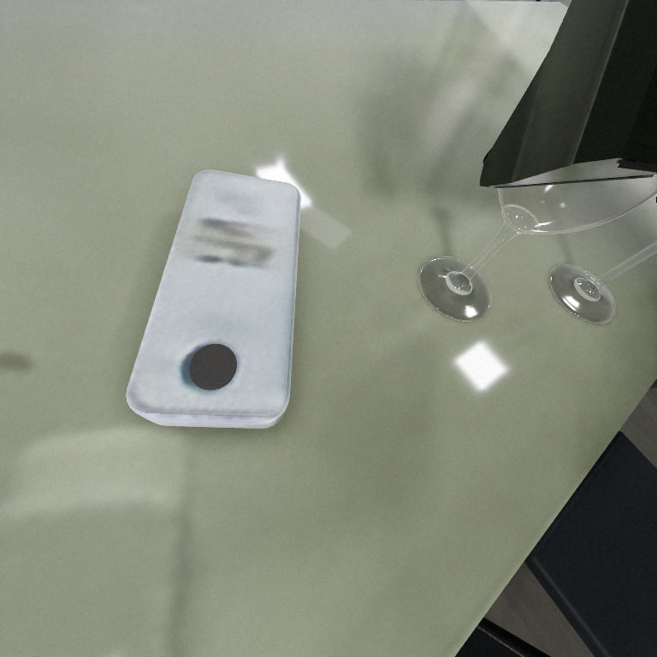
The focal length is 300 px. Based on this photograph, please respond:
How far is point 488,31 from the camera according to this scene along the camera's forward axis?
49.3 cm

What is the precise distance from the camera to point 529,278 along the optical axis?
0.236 meters

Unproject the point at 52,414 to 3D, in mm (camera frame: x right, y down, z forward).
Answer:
(-123, 38, 134)

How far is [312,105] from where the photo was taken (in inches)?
11.44

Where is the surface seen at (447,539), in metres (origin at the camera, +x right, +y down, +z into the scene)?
(0.056, 0.099, 0.141)

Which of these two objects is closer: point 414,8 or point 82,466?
point 82,466

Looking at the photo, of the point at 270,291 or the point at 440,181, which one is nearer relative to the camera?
the point at 270,291

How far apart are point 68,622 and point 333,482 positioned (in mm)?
106

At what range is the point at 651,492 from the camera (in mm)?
489

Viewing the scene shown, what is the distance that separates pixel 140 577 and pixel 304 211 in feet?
0.714

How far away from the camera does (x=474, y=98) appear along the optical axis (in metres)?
0.366

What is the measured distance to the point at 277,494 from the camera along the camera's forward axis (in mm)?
137

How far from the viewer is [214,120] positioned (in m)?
0.252

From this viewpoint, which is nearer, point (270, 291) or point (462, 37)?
point (270, 291)

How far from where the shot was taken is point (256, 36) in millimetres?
333

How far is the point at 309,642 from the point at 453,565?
69 mm

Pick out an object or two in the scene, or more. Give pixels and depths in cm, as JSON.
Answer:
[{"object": "tall clear wine glass", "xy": [574, 293], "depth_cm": 23.1}, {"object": "white rectangular box", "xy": [228, 222], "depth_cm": 16.6}]
